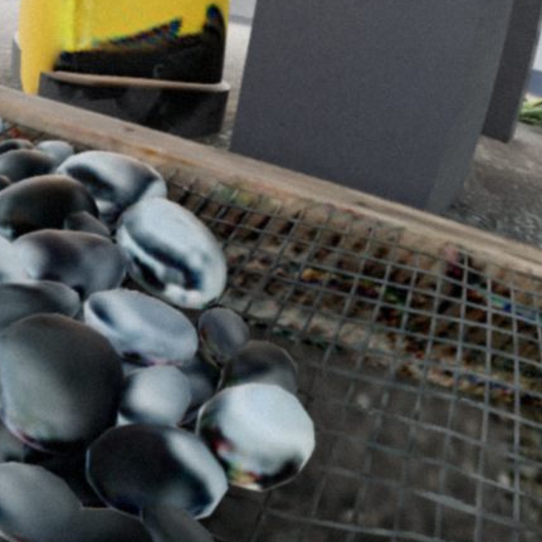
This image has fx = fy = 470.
The spot at (472, 219) and the wooden mesh tray at (458, 296) differ in depth, and the closer of them is the wooden mesh tray at (458, 296).
The distance from the camera to the spot at (302, 458) comes out to 6.9 cm.
From the camera, the spot at (364, 289) is more distant than the spot at (233, 528) by 5.1 cm.
Going straight from the spot at (472, 219) to the wooden mesh tray at (458, 296) covers 20.4 cm.
By my estimate, the spot at (234, 193) is 14.9 cm from the camera.
